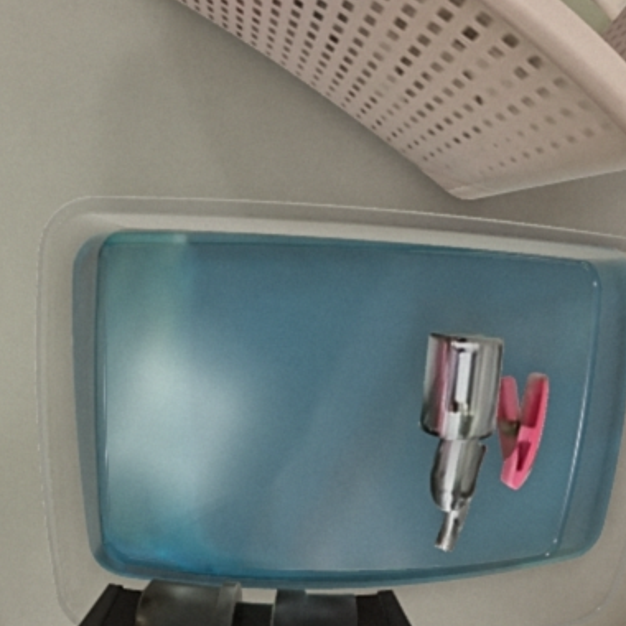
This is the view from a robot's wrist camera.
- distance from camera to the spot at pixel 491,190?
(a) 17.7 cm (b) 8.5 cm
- (a)
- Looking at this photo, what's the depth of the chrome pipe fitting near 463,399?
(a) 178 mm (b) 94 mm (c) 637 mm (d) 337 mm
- (a)
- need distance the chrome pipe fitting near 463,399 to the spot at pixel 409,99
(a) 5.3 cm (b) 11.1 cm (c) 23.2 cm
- (b)
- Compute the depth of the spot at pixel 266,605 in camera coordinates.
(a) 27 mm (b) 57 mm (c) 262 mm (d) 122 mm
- (d)
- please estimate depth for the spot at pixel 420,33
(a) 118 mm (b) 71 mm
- (a)
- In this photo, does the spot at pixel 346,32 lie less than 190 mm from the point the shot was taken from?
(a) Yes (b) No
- (a)
